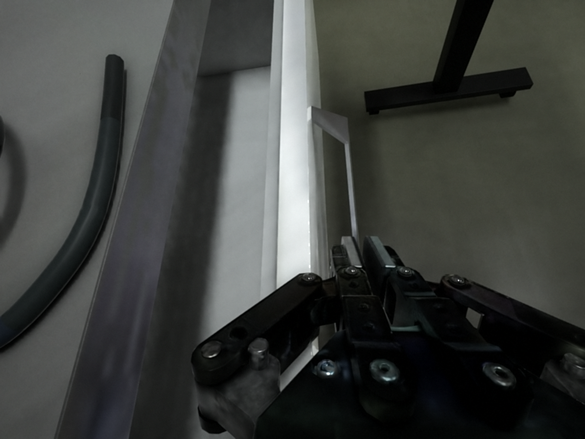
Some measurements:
Operator: camera to the spot at pixel (177, 171) distance pls
Measure in centimeters. Reply in plain English.
Robot: Approximately 17.7cm.
Operator: camera-to-spot at pixel (44, 115) minus camera-to-spot at pixel (0, 318) in centimeters? Reply in plain English.
Robot: The spot at pixel (44, 115) is 5.6cm farther back.
Operator: Are the camera and the spot at pixel (94, 232) separated by more than 30cm?
Robot: No
Operator: Check whether the spot at pixel (137, 72) lies at a greater depth than the spot at pixel (514, 160).
Robot: No
